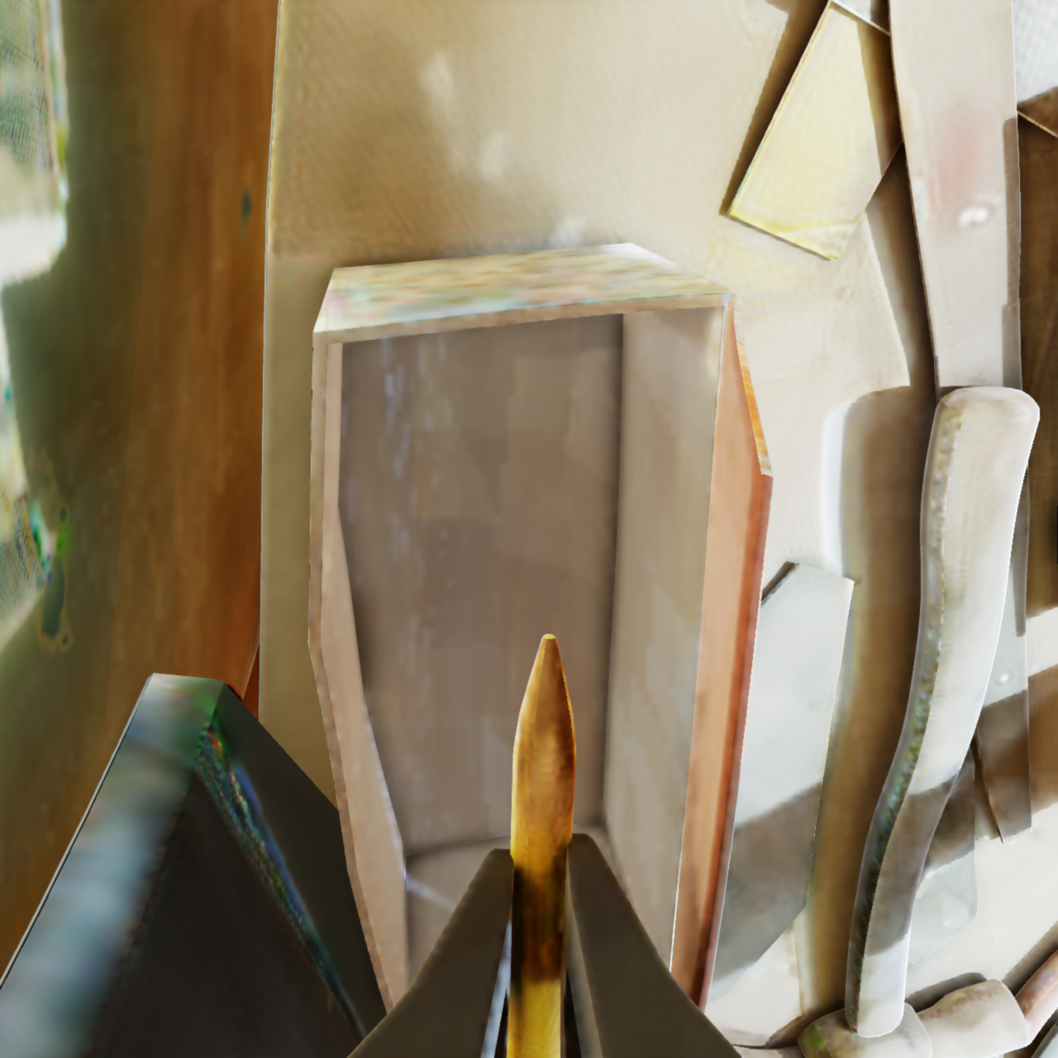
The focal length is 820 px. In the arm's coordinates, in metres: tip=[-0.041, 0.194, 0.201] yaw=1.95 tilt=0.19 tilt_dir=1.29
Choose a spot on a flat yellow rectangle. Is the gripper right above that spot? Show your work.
Flat yellow rectangle: at (841, 122)
Spot straight below the gripper: (482, 503)
Offset right in the image ≈ 0.077 m
Offset up in the image ≈ 0.085 m
Image right, in the arm's axes = (cos(yaw), sin(yaw)) = (cos(1.95), sin(1.95)) = (-0.370, 0.929)
Image up, in the arm's axes = (-sin(yaw), cos(yaw)) = (-0.929, -0.370)
Move = offset right * image right + offset up * image up = 0.077 * (-0.370, 0.929) + 0.085 * (-0.929, -0.370) = (-0.107, 0.040) m
Goal = tip + move = (-0.041, 0.194) + (-0.107, 0.040) = (-0.148, 0.234) m
Length of the move = sqrt((-0.107)^2 + 0.040^2) = 0.114 m
Lined up (within 0.02 m)? 0.114 >= 0.02, so no
